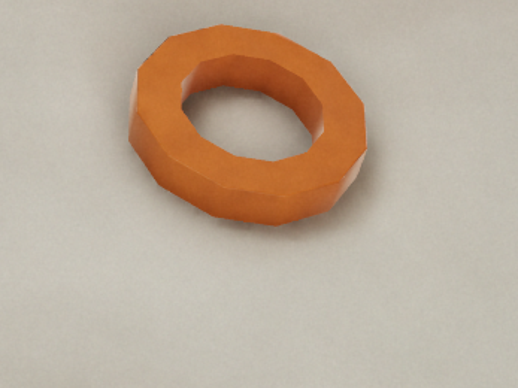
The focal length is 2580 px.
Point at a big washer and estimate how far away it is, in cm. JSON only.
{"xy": [230, 60], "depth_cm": 34.8}
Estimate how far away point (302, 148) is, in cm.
34.6
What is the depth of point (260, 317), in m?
0.322
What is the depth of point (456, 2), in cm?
37.5
